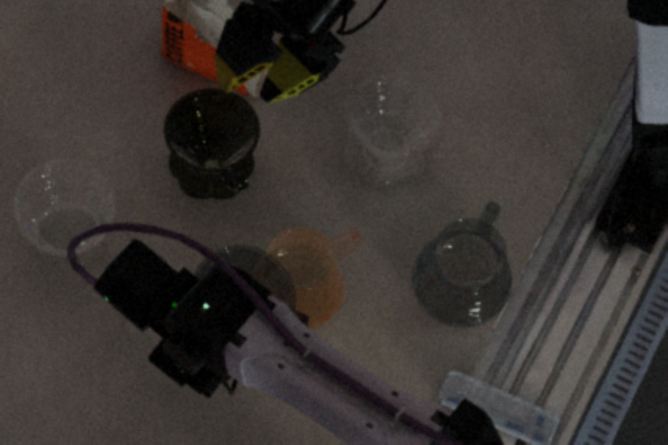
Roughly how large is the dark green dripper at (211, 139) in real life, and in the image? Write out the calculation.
Physical span: about 12.3 cm
Endpoints: (211, 87), (211, 197)
Span in the image = 197 - 87 = 110 px
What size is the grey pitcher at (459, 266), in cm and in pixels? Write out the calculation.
Physical span: about 11.7 cm
Endpoints: (452, 222), (470, 327)
Span in the image = sqrt((470 - 452)^2 + (327 - 222)^2) = 107 px
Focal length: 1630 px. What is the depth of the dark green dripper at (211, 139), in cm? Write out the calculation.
Distance = focal length * physical span / span in the image = 1630 * 12.3 / 110 = 182.3 cm
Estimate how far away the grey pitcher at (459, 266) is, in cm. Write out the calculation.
Distance = focal length * physical span / span in the image = 1630 * 11.7 / 107 = 178.2 cm
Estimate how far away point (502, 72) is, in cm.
194.5
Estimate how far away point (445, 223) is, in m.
1.85
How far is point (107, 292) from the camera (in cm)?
139.3
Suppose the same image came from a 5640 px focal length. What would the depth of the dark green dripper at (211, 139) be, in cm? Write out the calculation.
Distance = focal length * physical span / span in the image = 5640 * 12.3 / 110 = 630.7 cm
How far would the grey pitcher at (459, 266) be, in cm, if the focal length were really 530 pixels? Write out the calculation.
Distance = focal length * physical span / span in the image = 530 * 11.7 / 107 = 58.0 cm
